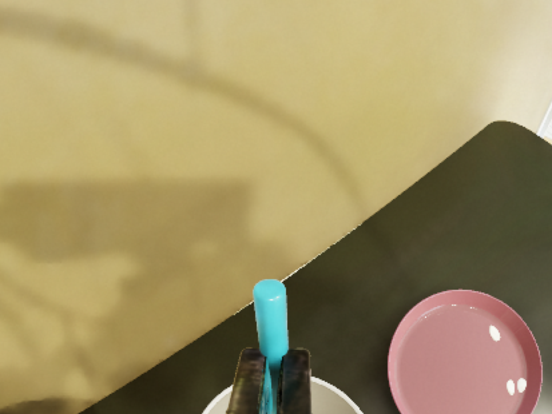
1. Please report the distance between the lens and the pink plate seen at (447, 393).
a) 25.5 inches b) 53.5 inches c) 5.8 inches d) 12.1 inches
d) 12.1 inches
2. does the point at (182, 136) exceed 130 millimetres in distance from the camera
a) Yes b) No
a) Yes
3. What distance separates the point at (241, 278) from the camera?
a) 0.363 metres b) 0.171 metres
a) 0.363 metres
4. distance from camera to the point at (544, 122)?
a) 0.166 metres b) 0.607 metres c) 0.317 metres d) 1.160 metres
d) 1.160 metres
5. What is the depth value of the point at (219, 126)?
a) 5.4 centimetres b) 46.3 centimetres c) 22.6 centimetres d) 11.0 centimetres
c) 22.6 centimetres
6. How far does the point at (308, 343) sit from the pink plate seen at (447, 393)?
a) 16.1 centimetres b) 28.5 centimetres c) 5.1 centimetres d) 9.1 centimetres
a) 16.1 centimetres
